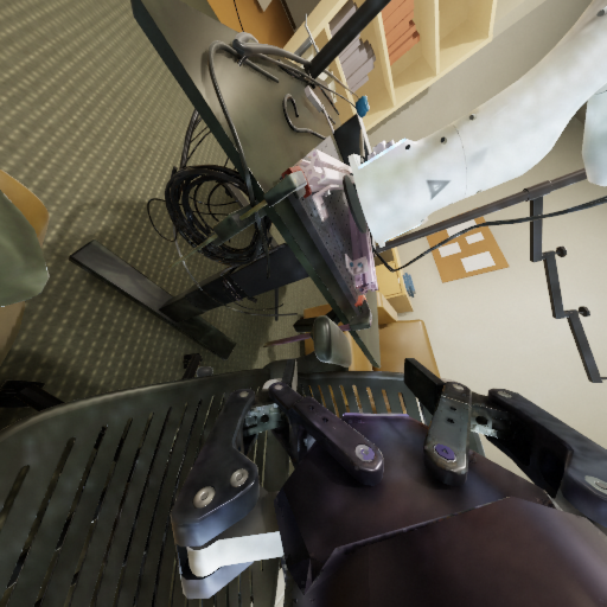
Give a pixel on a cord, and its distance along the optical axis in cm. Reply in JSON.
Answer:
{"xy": [222, 45], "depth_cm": 19.7}

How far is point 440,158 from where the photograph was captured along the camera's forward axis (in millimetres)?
262

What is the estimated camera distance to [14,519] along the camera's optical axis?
7.32 inches

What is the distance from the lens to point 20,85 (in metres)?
0.570

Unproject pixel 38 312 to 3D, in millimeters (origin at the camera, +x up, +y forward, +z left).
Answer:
(-24, 501, 721)

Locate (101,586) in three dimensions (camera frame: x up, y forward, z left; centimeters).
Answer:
(-35.0, 22.8, 25.0)

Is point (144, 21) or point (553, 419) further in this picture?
point (144, 21)

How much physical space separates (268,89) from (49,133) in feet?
2.814

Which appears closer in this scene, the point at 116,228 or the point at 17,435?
the point at 17,435

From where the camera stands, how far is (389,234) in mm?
356

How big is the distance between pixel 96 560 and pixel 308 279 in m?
1.722

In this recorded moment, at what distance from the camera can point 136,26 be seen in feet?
3.081

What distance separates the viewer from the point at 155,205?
813 millimetres

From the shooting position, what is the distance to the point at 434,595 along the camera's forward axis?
24 millimetres

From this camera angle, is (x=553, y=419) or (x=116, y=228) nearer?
(x=553, y=419)

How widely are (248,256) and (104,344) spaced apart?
2.012ft

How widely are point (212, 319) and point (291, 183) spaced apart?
2.841 ft

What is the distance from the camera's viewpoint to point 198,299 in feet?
1.800
